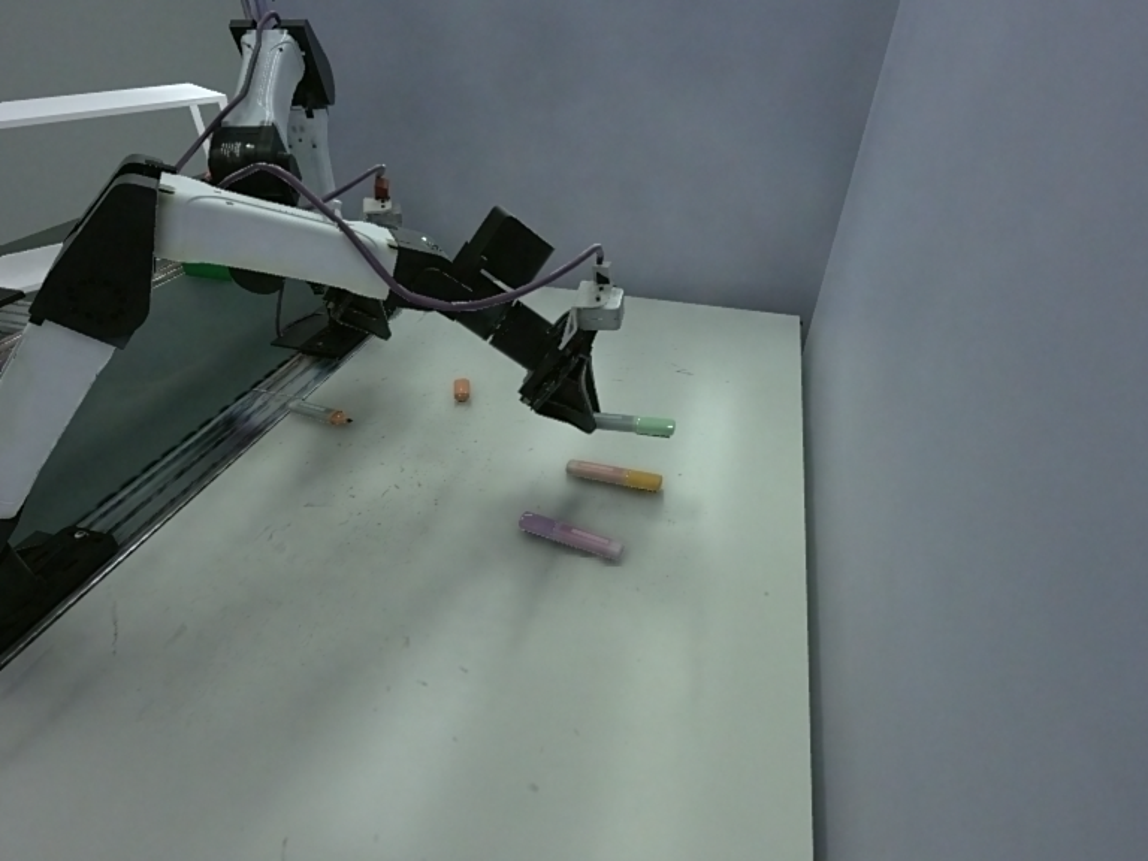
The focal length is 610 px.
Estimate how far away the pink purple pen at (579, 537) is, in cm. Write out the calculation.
Physical size: about 8.0 cm
Edge pixels: (553, 529), (623, 552)
Apparent size = sqrt((623 - 553)^2 + (552 - 529)^2) = 74 px
Depth = focal length * physical size / apparent size = 610 * 8.0 / 74 = 65.9 cm
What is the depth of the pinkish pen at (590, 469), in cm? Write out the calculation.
Physical size: about 7.8 cm
Edge pixels: (566, 465), (627, 477)
Apparent size = sqrt((627 - 566)^2 + (477 - 465)^2) = 62 px
Depth = focal length * physical size / apparent size = 610 * 7.8 / 62 = 76.7 cm
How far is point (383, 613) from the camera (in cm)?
60.8
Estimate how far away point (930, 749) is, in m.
0.327
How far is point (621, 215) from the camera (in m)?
1.129
